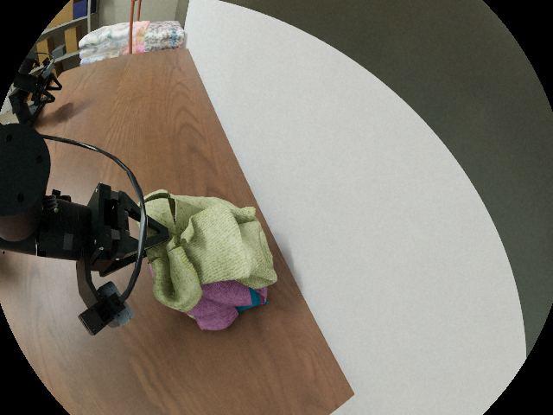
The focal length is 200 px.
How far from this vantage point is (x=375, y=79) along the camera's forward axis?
155mm

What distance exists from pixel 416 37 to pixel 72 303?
607 mm

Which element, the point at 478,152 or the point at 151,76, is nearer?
the point at 478,152

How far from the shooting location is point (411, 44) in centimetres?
11.1

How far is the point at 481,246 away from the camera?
103mm

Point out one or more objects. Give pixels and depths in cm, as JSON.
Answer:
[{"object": "light green cloth", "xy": [190, 252], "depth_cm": 22.9}]

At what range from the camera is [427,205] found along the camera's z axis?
0.15m

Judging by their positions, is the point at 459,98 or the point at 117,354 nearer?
the point at 459,98

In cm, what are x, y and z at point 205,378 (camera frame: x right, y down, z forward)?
(-11.8, 28.4, 23.5)

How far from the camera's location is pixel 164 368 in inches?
8.66

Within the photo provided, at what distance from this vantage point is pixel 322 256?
0.30 meters

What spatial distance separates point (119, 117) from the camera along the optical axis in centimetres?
44.3

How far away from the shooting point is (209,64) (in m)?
0.56

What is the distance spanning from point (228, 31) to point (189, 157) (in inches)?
14.54

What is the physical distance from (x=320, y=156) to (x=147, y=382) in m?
0.45

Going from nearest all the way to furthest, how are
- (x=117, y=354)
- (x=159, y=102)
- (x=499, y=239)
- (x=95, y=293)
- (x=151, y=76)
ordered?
1. (x=499, y=239)
2. (x=95, y=293)
3. (x=117, y=354)
4. (x=159, y=102)
5. (x=151, y=76)

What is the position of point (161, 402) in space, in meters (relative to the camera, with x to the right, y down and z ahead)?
(-0.192, 0.324, 0.180)

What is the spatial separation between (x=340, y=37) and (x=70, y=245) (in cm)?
35.2
